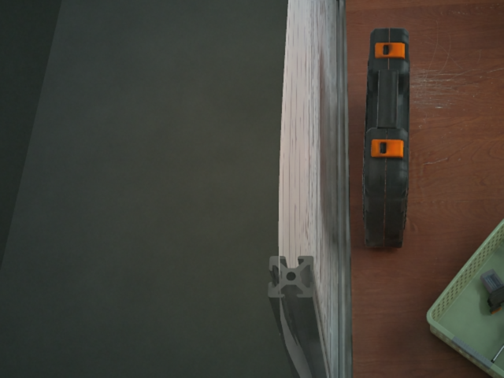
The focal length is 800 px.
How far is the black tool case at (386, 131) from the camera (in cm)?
156.5
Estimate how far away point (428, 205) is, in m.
1.679
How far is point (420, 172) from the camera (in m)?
1.720
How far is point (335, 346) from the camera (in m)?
1.568
